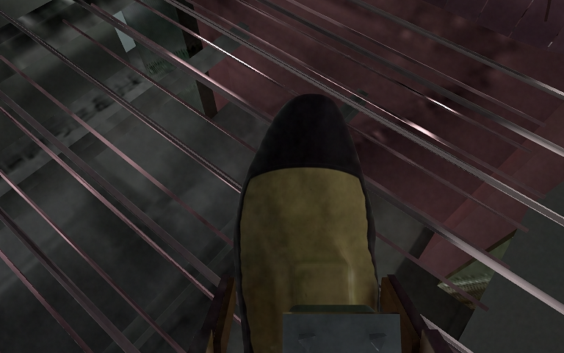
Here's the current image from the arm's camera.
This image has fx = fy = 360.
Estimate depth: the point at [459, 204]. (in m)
about 0.865 m
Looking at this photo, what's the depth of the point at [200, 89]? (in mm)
about 1057 mm
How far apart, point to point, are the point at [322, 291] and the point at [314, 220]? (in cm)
about 6.1 cm
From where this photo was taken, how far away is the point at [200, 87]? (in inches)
about 41.5 in
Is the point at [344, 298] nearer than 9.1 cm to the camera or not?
nope
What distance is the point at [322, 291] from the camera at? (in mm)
about 140 mm
